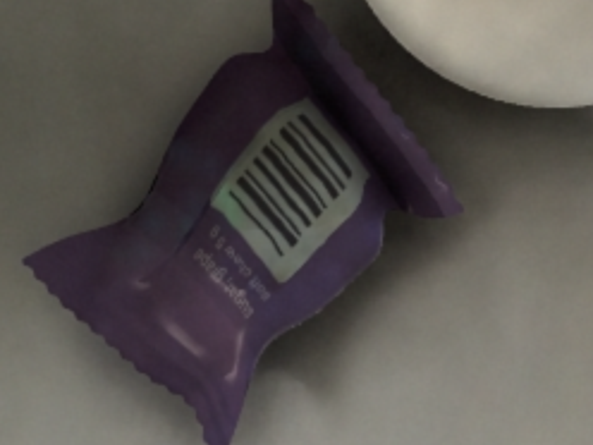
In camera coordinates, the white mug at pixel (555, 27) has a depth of 23.5 cm.
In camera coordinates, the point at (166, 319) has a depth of 28.9 cm.
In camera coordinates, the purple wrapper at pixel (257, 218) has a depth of 28.2 cm.
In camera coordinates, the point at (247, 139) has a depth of 29.0 cm.
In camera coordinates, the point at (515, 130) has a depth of 30.4 cm.
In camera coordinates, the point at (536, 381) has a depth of 29.8 cm.
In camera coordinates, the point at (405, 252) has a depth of 30.0 cm.
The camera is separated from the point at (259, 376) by 29.6 cm.
